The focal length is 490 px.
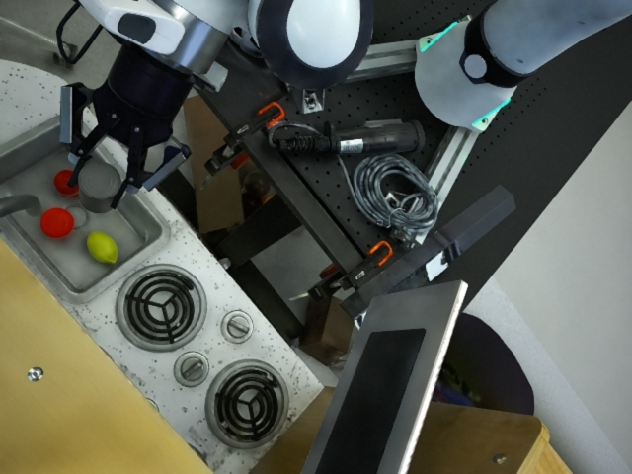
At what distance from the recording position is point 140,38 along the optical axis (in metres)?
0.43

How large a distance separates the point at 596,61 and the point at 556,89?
190 millimetres

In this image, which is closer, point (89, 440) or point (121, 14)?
point (89, 440)

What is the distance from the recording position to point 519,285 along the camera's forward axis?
1.84m

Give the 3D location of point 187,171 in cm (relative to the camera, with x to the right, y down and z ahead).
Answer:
(-37.1, -18.9, 140.3)

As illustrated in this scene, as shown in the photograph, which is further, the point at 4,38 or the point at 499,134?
the point at 4,38

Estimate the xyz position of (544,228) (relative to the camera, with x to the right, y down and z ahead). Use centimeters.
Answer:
(92.0, -3.4, 196.2)

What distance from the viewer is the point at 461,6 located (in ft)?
3.19

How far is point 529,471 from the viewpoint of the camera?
405 millimetres

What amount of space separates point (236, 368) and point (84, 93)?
461 millimetres

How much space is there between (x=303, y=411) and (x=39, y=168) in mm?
584

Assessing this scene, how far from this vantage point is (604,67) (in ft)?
3.80

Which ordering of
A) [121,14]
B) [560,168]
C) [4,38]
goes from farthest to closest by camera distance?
[4,38], [560,168], [121,14]

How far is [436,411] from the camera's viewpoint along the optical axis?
1.806 ft

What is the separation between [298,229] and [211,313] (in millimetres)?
694

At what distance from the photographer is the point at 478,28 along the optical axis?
67.9 centimetres

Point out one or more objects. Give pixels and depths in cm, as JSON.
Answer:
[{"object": "yellow green lemon", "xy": [96, 240], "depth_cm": 76.3}, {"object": "red tomato", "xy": [64, 222], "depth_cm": 74.8}, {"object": "stove knob", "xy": [197, 366], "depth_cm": 73.7}, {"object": "grey cable", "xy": [415, 220], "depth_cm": 73.7}, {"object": "black cylinder", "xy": [382, 141], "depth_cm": 76.1}, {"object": "microwave door", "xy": [367, 408], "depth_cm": 50.0}]

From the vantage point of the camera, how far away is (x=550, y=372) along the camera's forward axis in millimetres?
1812
